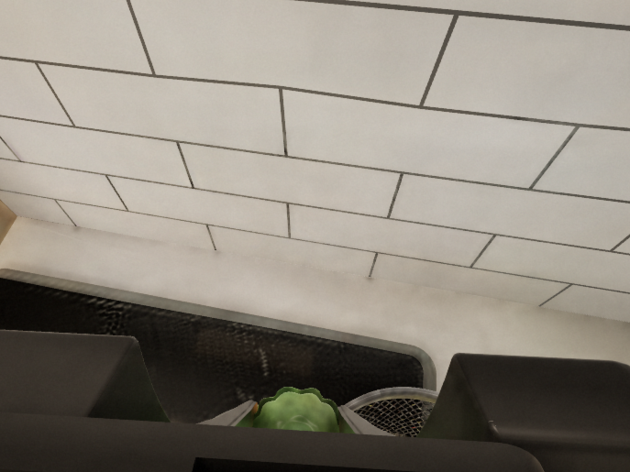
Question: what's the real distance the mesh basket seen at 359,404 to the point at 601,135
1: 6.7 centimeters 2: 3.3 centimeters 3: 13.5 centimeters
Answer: 3: 13.5 centimeters

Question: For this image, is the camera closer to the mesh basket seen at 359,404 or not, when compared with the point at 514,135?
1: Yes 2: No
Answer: 2: No

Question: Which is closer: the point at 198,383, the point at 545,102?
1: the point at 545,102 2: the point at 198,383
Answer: 1: the point at 545,102

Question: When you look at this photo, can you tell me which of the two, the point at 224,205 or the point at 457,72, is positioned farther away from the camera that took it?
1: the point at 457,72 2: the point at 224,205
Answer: 2: the point at 224,205

